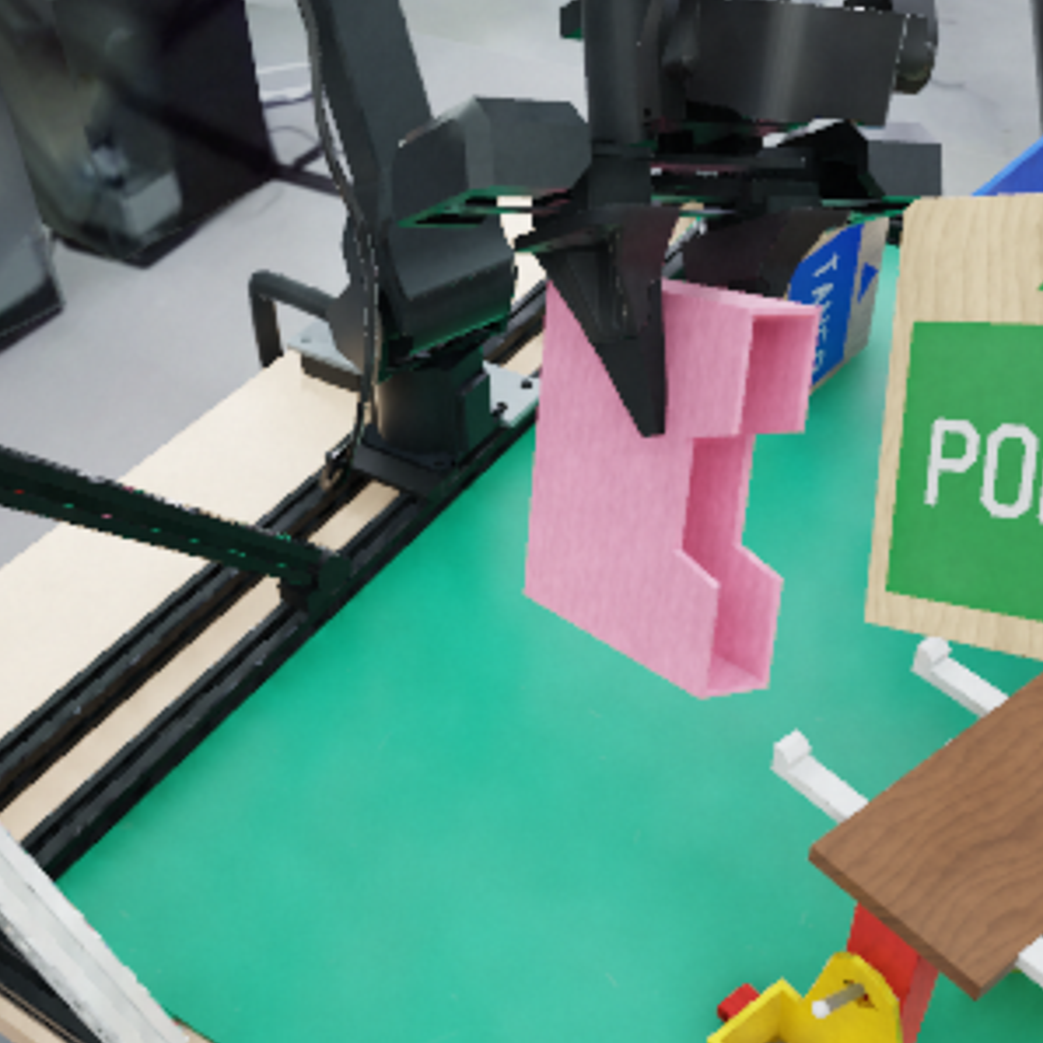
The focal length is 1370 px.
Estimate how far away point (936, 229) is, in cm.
36.7
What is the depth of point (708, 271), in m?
0.476
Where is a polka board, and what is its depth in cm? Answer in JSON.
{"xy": [1013, 337], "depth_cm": 35.4}
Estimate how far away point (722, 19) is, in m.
0.389
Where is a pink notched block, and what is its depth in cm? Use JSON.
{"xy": [628, 512], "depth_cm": 47.6}
